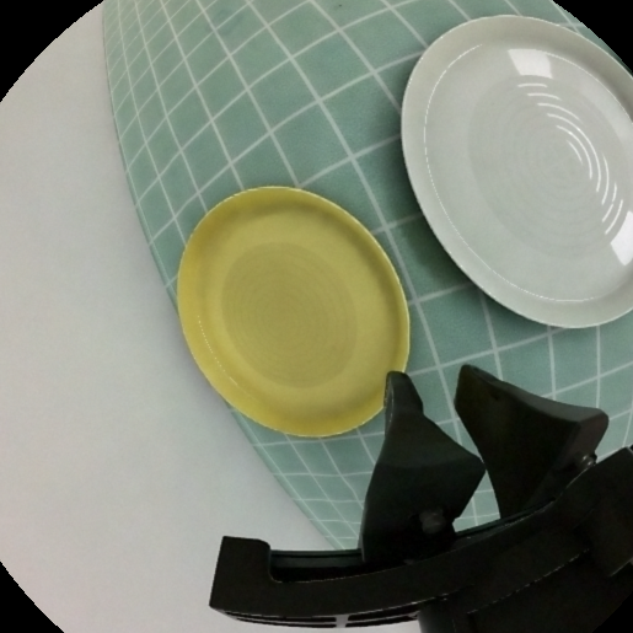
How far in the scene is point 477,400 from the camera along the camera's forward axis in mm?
96

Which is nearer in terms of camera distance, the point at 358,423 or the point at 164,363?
the point at 358,423

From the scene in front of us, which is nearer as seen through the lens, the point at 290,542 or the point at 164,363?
the point at 164,363

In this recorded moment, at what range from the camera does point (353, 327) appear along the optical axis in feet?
0.580

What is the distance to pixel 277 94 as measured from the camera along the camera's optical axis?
14.5 centimetres

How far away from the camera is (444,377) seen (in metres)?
0.166

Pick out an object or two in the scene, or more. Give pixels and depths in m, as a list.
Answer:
- white plate (593, 242): 0.097 m
- yellow plate (262, 341): 0.211 m

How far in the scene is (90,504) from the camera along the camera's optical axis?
11.8 cm

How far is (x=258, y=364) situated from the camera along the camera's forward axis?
0.221m

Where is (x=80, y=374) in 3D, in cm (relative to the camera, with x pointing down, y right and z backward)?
(4.0, -18.0, -15.3)

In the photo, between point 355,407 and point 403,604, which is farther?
point 355,407

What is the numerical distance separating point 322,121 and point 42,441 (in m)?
0.283

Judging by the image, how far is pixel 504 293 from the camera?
0.124 meters

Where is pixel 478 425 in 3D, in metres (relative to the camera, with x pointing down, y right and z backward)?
(0.044, 0.066, -0.093)

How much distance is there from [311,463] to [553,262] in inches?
10.38

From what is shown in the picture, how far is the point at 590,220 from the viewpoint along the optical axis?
0.308 ft

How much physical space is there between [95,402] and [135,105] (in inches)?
11.53

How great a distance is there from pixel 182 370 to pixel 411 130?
0.845 feet
